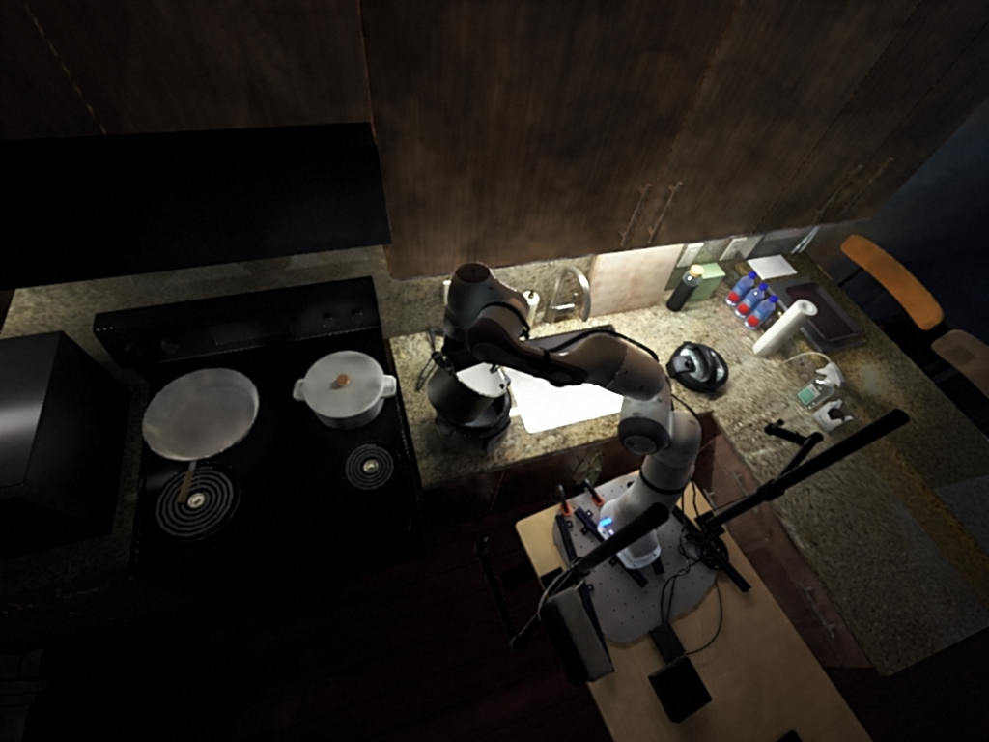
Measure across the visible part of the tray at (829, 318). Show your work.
True size ≈ 29.2 cm
Opposite edges: (797, 285), (846, 338)
Size in pixels = √((846 − 797)² + (338 − 285)²) = 72 px
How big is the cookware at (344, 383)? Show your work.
True size ≈ 24.4 cm
Opposite edges: (307, 402), (380, 366)
Size in pixels = √((380 − 307)² + (402 − 366)²) = 81 px
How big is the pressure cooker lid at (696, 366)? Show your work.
True size ≈ 22.2 cm
Opposite edges: (673, 351), (723, 384)
Size in pixels = √((723 − 673)² + (384 − 351)²) = 60 px
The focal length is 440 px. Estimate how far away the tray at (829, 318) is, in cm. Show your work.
Distance from the camera = focal length × true size / size in pixels = 440 × 29.2 / 72 = 178.4 cm
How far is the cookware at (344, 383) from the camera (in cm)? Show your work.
Distance from the camera = focal length × true size / size in pixels = 440 × 24.4 / 81 = 132.5 cm
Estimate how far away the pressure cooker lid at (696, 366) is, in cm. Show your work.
Distance from the camera = focal length × true size / size in pixels = 440 × 22.2 / 60 = 162.8 cm
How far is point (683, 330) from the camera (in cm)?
190.2
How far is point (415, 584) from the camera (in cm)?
203.3
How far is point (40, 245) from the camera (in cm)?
65.4
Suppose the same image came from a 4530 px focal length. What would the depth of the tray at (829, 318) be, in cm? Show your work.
Distance from the camera = focal length × true size / size in pixels = 4530 × 29.2 / 72 = 1837.2 cm
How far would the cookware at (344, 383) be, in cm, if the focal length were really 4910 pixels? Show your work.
Distance from the camera = focal length × true size / size in pixels = 4910 × 24.4 / 81 = 1479.1 cm
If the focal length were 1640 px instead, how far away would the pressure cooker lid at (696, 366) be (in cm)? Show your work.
Distance from the camera = focal length × true size / size in pixels = 1640 × 22.2 / 60 = 606.8 cm
